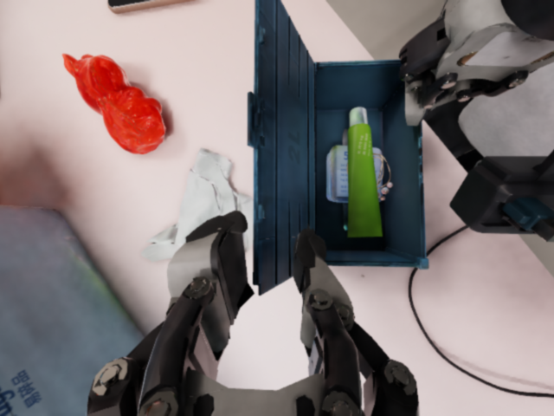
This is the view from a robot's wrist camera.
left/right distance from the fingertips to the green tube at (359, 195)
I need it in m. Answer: right 0.096 m
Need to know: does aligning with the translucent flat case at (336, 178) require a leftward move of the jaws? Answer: no
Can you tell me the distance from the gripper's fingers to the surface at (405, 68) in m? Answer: 0.154 m
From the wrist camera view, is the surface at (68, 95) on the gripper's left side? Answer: yes
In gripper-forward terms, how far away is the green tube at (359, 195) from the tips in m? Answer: 0.111 m
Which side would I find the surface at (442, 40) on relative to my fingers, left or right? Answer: right
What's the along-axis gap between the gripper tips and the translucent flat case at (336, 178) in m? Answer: 0.132 m
